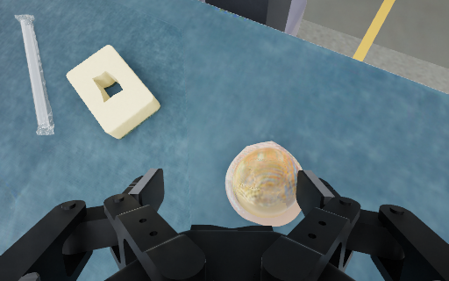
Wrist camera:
How far is it from the fingertips to the orange dome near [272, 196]? Use inches.
=> 2.9 inches
The yellow sponge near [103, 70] is the target. How far do I shift sideways and vertically to align? Use inches.
=> 6.4 inches to the left, then 3.0 inches up
How should the TCP move, along its own three axes, to reach the wrapped tube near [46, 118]? Use inches.
=> 9.5 inches to the left, then 0.6 inches up, then 6.1 inches forward
Teleop question: on the wrist feed, do I drive up or down to aim at point [124, 119]?
=> Up
Fingertips: closer than 8.1 inches to point [278, 154]? (Y/N)
=> Y
How far does the hand need to go straight ahead to be even with the yellow sponge? Use inches.
=> 6.5 inches
